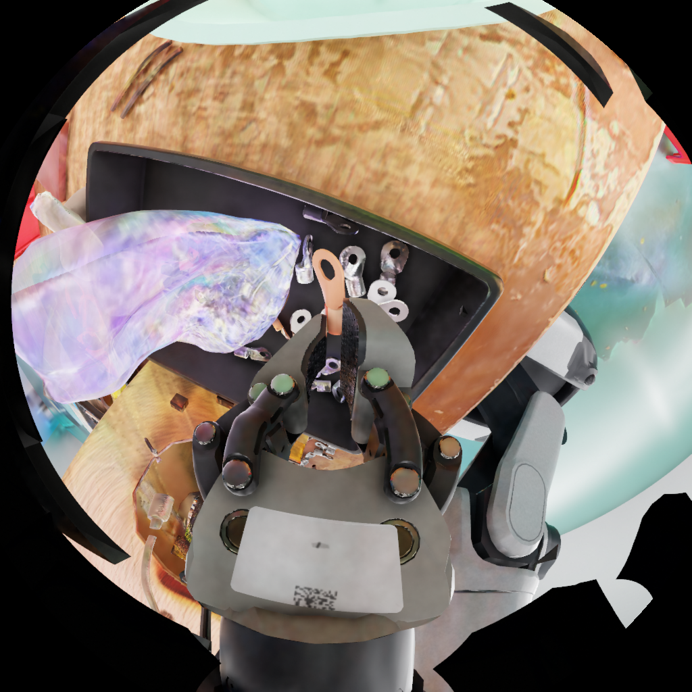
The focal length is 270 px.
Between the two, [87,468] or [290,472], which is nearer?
[290,472]

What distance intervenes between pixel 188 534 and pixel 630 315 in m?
1.67

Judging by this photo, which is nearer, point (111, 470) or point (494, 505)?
point (111, 470)

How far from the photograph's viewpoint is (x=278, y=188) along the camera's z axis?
0.14 m

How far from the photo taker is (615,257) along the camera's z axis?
26.74 inches

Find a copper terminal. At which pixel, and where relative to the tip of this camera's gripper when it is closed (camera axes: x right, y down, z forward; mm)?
[333, 295], offset (0, -8, -19)

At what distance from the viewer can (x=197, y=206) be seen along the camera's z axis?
0.676 feet

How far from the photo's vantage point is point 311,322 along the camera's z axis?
117 mm

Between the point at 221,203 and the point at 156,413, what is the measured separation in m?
0.25

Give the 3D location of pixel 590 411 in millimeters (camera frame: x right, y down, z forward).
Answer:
(1495, 399, 1173)

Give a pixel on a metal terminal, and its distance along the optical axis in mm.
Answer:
[394, 267], 214 mm

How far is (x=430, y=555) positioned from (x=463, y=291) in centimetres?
17.3

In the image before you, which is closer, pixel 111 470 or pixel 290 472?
pixel 290 472

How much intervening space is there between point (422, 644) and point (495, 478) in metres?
0.31

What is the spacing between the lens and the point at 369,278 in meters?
0.23

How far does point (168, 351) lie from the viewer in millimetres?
287

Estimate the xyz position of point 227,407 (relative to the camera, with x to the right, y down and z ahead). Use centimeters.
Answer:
(-15.1, 7.9, 32.0)

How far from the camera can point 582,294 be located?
82.0cm

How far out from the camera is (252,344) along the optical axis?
0.30 metres
